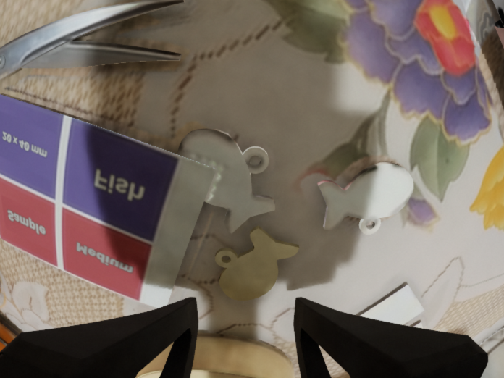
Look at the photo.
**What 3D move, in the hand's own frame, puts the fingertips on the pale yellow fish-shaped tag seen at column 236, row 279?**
4 millimetres to the left / 10 millimetres up / 12 millimetres forward

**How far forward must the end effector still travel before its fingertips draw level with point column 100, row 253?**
9 millimetres

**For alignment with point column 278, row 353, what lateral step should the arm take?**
19 millimetres to the right

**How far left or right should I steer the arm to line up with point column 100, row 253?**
68 millimetres to the left

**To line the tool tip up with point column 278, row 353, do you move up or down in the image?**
down

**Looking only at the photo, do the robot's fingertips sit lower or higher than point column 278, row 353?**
higher

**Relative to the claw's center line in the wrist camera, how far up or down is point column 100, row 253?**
21 millimetres up

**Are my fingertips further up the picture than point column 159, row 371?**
yes

